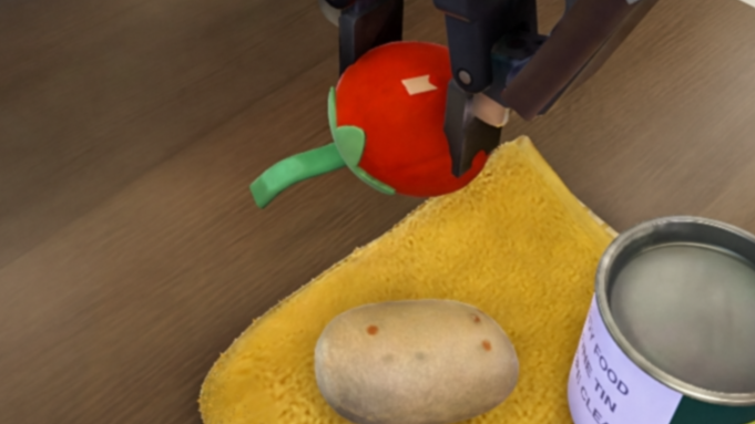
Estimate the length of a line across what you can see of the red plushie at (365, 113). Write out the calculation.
True size ≈ 4.1 cm
Edges: (362, 56), (371, 186)
Size in pixels = √((371 − 362)² + (186 − 56)²) = 130 px
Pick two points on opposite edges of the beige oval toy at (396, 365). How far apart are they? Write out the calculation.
True size ≈ 5.9 cm
Edges: (315, 371), (517, 357)
Size in pixels = √((517 − 315)² + (371 − 357)²) = 202 px
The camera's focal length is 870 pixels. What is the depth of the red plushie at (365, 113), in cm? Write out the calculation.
Depth = focal length × true size / size in pixels = 870 × 4.1 / 130 = 27.4 cm
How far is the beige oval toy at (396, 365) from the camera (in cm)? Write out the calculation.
Depth = focal length × true size / size in pixels = 870 × 5.9 / 202 = 25.4 cm
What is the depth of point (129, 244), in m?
0.34
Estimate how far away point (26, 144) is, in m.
0.38
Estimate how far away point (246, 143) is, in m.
0.39
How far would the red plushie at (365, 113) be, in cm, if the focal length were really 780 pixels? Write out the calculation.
Depth = focal length × true size / size in pixels = 780 × 4.1 / 130 = 24.6 cm
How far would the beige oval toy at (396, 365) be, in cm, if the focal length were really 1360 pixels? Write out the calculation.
Depth = focal length × true size / size in pixels = 1360 × 5.9 / 202 = 39.7 cm
